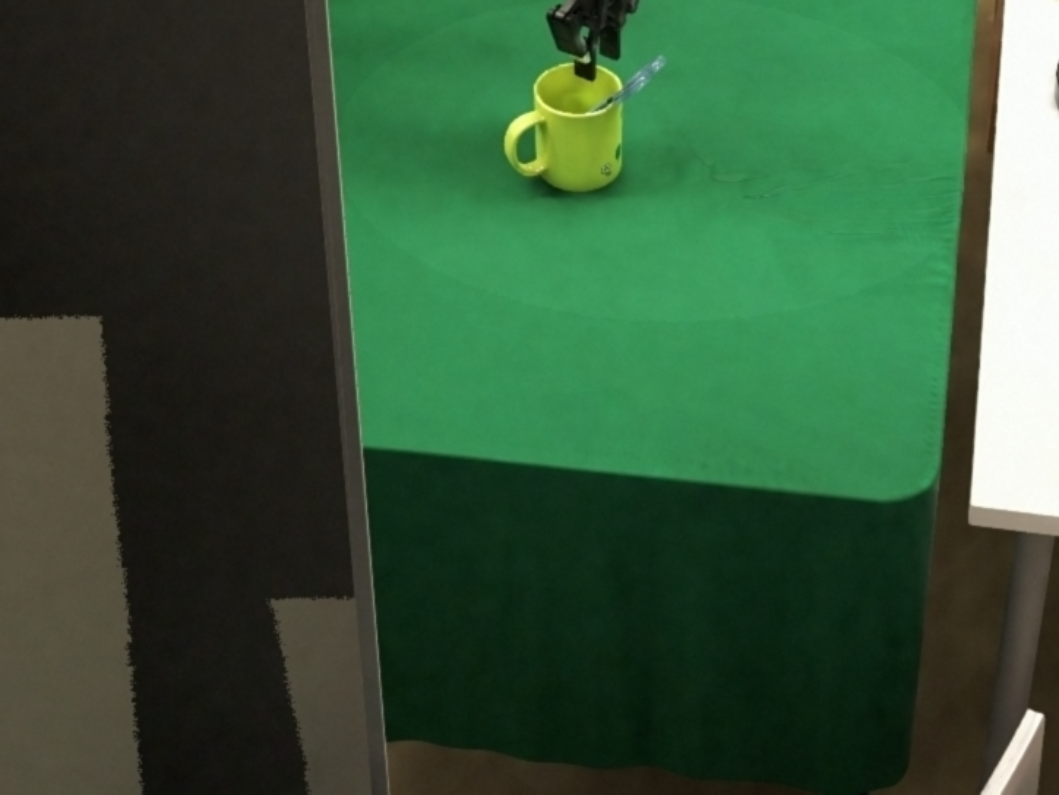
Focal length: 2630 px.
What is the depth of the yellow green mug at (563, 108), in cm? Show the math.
Physical span ≈ 12.1 cm
Edges: (562, 188), (564, 64)
Span in pixels = √((564 − 562)² + (188 − 64)²) = 124 px
Depth = focal length × physical span / span in pixels = 2630 × 12.1 / 124 = 256.6 cm
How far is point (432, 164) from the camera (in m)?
2.594
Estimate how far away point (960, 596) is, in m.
3.171
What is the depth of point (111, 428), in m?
1.185
